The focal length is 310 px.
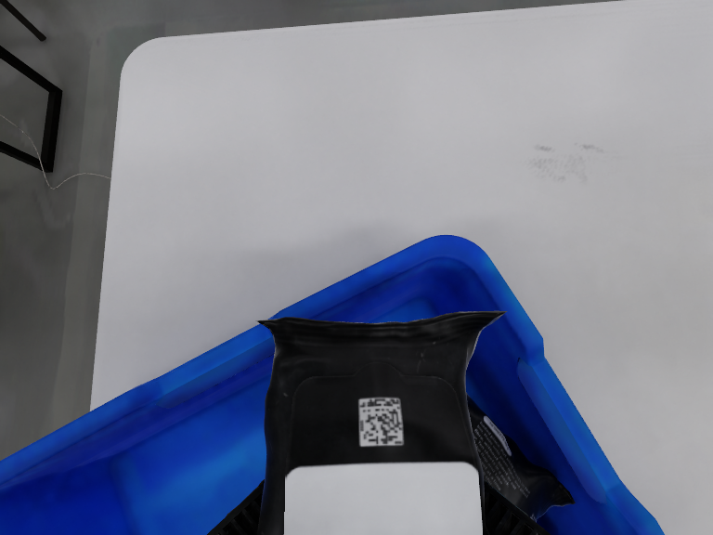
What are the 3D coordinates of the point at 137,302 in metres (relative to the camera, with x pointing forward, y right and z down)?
(0.250, -0.178, 0.028)

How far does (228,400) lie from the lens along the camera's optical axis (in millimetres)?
232

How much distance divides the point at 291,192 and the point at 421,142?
4.69 inches

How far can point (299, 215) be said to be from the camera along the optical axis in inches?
10.07

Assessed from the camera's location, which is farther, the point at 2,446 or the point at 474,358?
the point at 2,446

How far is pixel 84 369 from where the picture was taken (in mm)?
996

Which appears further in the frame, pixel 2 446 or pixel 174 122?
pixel 2 446

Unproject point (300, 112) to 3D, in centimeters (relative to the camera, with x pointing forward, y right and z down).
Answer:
(27.1, -5.0, -13.6)

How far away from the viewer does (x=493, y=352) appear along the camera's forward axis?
18.5 centimetres

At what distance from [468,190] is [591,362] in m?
0.159

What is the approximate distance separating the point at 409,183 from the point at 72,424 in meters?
0.263

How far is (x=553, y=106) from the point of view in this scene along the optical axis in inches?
10.27

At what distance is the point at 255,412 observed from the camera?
230 millimetres

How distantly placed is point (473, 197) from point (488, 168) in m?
0.029

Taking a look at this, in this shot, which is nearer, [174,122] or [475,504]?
[475,504]

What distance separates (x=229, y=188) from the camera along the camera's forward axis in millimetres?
263

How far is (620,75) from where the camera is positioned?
263 millimetres
